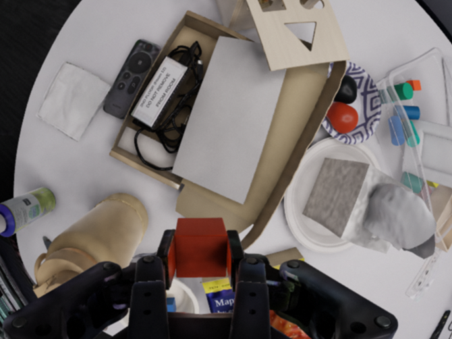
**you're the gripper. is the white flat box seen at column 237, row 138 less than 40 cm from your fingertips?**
Yep.

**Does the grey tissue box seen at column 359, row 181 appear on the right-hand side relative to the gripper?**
Yep.

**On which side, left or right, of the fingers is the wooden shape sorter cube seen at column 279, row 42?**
Right.

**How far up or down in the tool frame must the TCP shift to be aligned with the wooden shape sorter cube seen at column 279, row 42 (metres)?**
Up: 0.177 m.

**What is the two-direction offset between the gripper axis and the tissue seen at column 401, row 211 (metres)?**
Right: 0.243 m, down: 0.018 m.

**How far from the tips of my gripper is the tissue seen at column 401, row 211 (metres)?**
0.258 m.

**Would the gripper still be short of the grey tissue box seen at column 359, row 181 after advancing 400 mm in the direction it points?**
Nope.

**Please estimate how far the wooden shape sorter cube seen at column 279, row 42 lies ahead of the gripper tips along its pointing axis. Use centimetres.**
16.3 cm.

